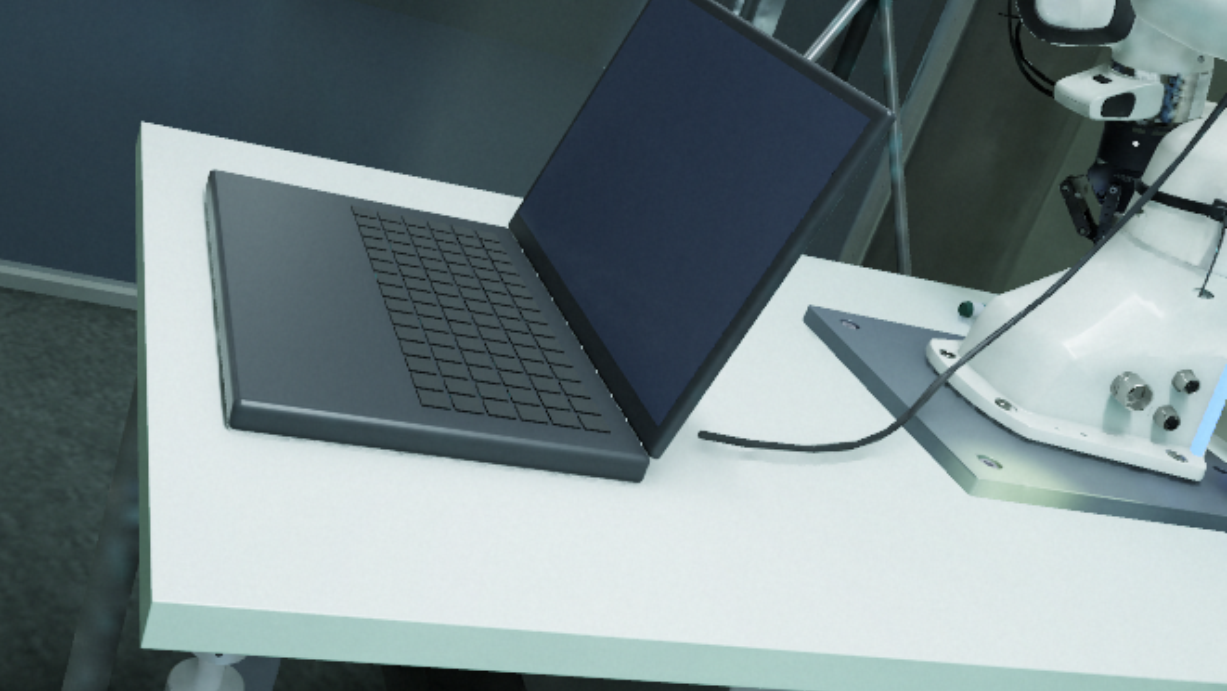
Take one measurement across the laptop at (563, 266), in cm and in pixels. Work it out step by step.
Real span: about 36.5 cm
Edges: (226, 412), (892, 124)
Apparent span = sqrt((892 - 226)^2 + (412 - 124)^2) = 726 px
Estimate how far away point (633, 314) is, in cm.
79.2
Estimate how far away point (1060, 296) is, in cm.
97.2
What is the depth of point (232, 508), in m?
0.59
